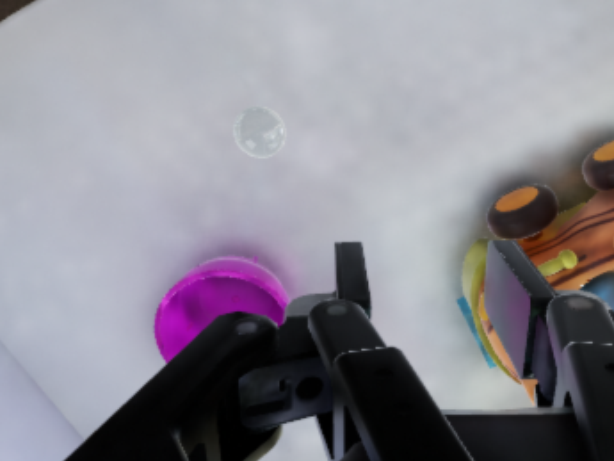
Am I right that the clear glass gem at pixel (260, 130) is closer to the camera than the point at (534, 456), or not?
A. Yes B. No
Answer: B.
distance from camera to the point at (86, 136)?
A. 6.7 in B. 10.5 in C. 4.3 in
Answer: B.
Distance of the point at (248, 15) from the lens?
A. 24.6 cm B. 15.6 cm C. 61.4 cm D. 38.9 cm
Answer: A.
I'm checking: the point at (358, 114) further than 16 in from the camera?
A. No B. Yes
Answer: A.
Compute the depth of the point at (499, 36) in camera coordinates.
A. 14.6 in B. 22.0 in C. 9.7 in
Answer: C.
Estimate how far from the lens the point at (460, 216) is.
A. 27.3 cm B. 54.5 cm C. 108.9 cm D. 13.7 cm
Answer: A.
